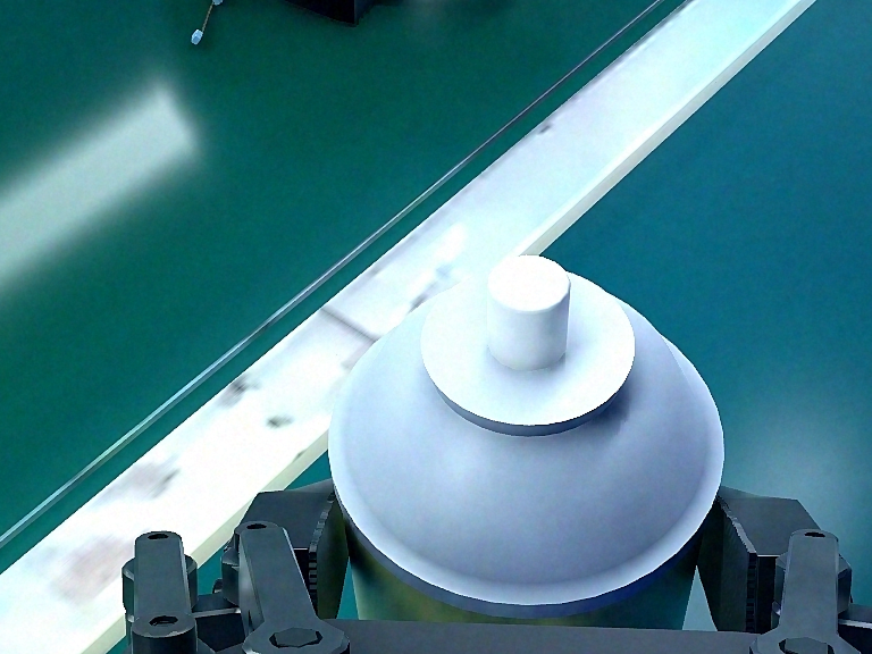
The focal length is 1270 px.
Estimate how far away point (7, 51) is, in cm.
62.5
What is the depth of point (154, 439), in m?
0.460
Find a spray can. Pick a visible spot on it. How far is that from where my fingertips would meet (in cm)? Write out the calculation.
Where the fingertips would meet: at (519, 489), depth ~ 24.1 cm
Spray can: at (511, 460), depth ~ 18.2 cm
Ahead = object depth - fingertip depth = 18.2 - 24.1 = -5.9 cm
Right of the fingertips ~ -0.5 cm
Down from the fingertips ~ -1.2 cm
Total distance = sqrt(ahead**2 + right**2 + down**2) = sqrt((-5.9)**2 + (-0.5)**2 + (-1.2)**2) = 6.0 cm
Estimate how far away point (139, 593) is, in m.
0.143
